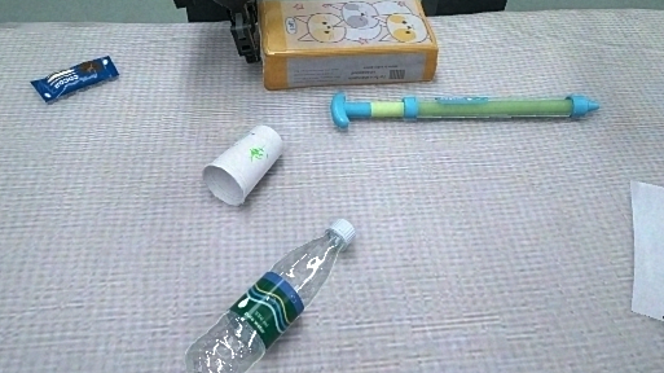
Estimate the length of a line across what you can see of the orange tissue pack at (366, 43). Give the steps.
Actual size: about 27.2 cm
Edges: (260, 45), (436, 42)
Apparent size = sqrt((436 - 260)^2 + (45 - 42)^2) = 176 px
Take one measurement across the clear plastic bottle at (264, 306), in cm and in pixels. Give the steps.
Actual size: about 5.7 cm
Edges: (248, 290), (287, 328)
Apparent size = sqrt((287 - 248)^2 + (328 - 290)^2) = 54 px
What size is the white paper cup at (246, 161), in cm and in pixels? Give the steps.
Actual size: about 11.5 cm
Edges: (213, 194), (276, 132)
Apparent size = sqrt((276 - 213)^2 + (194 - 132)^2) = 88 px
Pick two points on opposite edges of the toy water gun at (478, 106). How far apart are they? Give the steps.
Actual size: about 30.7 cm
Edges: (403, 107), (599, 105)
Apparent size = sqrt((599 - 403)^2 + (107 - 105)^2) = 196 px
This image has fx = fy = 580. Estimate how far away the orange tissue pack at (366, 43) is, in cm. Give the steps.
Depth = focal length * actual size / apparent size = 580 * 27.2 / 176 = 89.6 cm
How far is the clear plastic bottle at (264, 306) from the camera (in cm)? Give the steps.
Depth = focal length * actual size / apparent size = 580 * 5.7 / 54 = 61.2 cm
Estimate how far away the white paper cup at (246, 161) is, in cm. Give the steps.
Depth = focal length * actual size / apparent size = 580 * 11.5 / 88 = 75.8 cm
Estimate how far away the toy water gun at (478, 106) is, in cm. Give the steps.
Depth = focal length * actual size / apparent size = 580 * 30.7 / 196 = 90.8 cm
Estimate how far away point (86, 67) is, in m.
0.898
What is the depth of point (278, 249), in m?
0.717
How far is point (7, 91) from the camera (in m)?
0.879
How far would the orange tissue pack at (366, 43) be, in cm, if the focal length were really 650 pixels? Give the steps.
Depth = focal length * actual size / apparent size = 650 * 27.2 / 176 = 100.5 cm
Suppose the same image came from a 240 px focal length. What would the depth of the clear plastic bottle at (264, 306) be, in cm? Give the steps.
Depth = focal length * actual size / apparent size = 240 * 5.7 / 54 = 25.3 cm
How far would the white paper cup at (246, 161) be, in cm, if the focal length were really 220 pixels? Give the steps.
Depth = focal length * actual size / apparent size = 220 * 11.5 / 88 = 28.8 cm
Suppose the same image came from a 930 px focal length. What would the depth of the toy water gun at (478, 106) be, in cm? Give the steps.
Depth = focal length * actual size / apparent size = 930 * 30.7 / 196 = 145.7 cm
